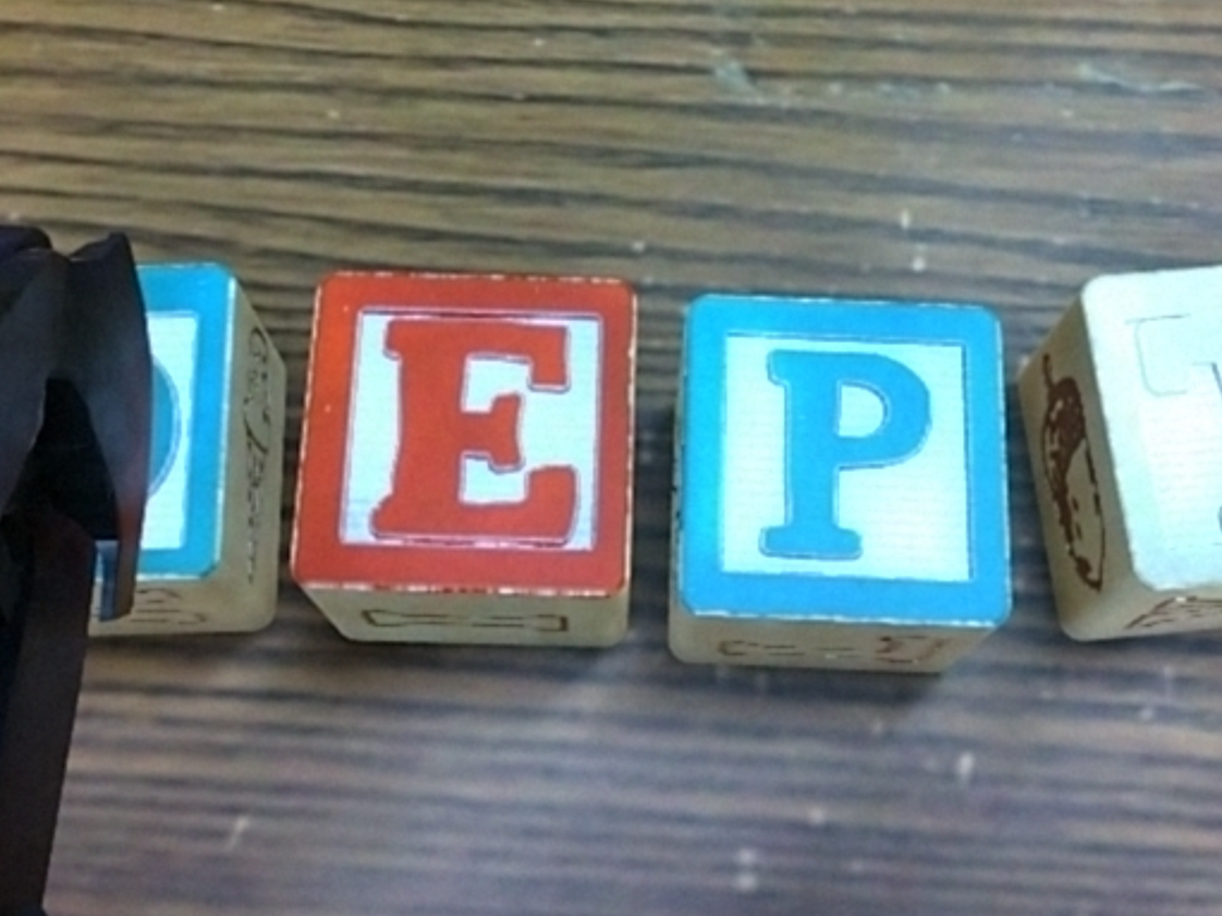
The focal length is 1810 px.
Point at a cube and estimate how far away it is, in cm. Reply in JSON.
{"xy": [857, 469], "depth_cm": 16.4}
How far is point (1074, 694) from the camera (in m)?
0.186
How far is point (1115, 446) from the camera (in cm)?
16.5
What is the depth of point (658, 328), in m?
0.201
